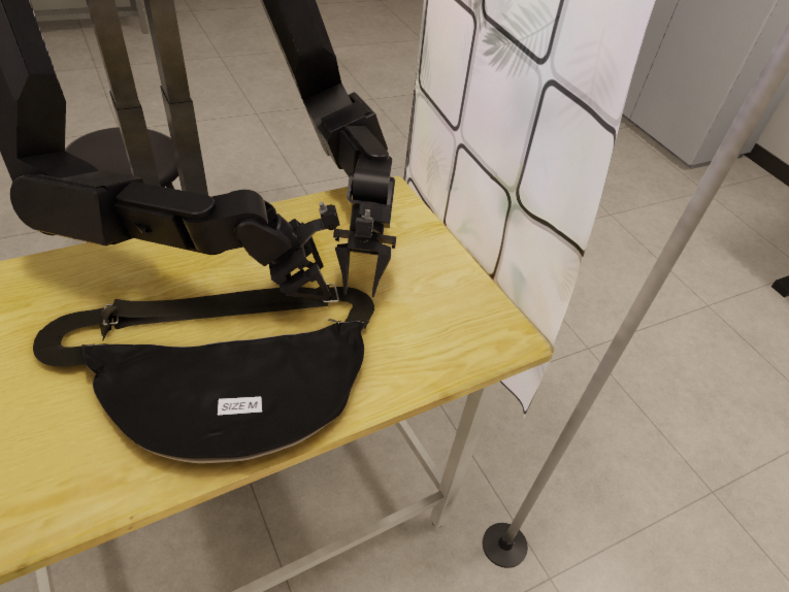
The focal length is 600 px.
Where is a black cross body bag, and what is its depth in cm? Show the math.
Pixel: (183, 417)
Endpoints: (103, 408), (353, 382)
Span in the image = √((353 - 103)² + (408 - 382)²) = 251 px
Actual span ≈ 34.6 cm
Distance = focal length × actual span / span in the image = 600 × 34.6 / 251 = 82.7 cm
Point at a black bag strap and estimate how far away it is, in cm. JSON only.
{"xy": [119, 308], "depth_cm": 93.6}
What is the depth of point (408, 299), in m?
1.057
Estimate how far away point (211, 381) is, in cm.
86.9
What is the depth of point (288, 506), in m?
1.561
